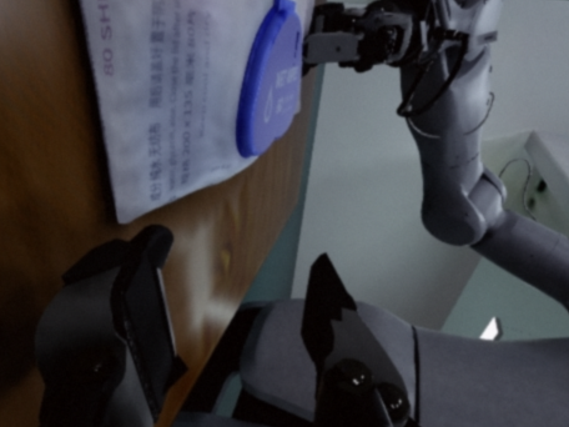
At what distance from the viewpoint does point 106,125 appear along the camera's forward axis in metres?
0.122

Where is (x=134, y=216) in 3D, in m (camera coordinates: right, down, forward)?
(-0.065, 0.002, 0.144)

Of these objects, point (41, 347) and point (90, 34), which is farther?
point (90, 34)

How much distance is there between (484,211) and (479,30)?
0.282 meters

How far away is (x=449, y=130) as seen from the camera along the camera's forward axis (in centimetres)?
49.2

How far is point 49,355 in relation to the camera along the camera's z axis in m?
0.073

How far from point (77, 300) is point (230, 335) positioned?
1.970ft

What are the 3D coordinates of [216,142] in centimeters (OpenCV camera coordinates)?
(-3.3, -3.3, 16.7)

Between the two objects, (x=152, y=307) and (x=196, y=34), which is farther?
(x=196, y=34)

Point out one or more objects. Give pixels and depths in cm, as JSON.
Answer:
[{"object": "white wet wipes pack", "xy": [164, 80], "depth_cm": 13.2}]

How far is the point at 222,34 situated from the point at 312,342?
12.4cm

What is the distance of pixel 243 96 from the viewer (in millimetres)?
167

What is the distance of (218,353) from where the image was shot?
2.253ft

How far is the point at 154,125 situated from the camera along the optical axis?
0.136 meters

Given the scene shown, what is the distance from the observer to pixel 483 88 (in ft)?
1.602

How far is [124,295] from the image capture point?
0.081 metres

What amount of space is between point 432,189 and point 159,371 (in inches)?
22.46
